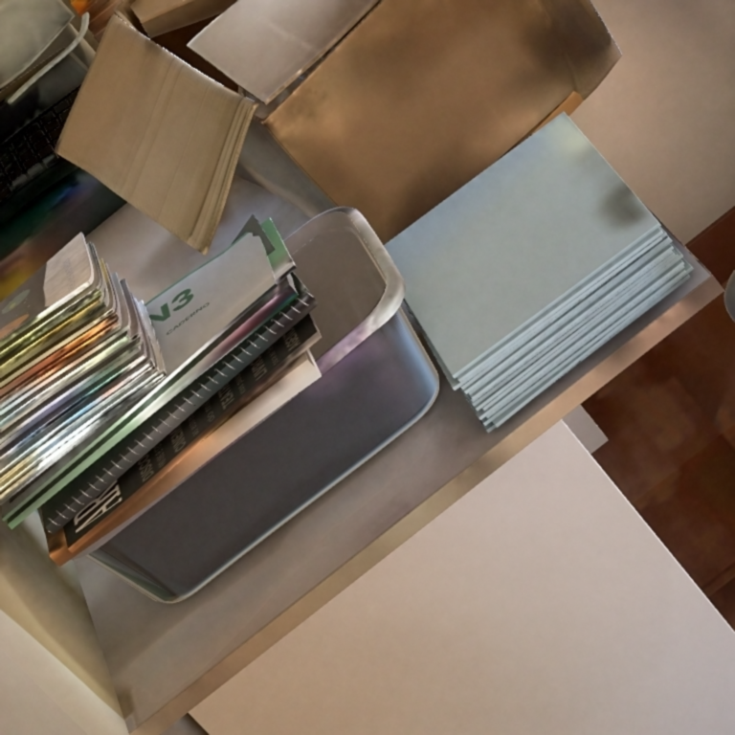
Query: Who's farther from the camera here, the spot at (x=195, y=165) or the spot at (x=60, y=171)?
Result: spot at (x=60, y=171)
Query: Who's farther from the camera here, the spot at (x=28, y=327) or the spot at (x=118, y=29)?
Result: spot at (x=118, y=29)
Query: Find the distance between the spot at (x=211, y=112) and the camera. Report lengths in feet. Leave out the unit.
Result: 8.8
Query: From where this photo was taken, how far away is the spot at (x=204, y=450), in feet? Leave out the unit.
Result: 7.8
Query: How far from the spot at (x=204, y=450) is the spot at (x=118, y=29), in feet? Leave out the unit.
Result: 2.3
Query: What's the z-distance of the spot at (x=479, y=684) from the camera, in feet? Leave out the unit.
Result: 8.6
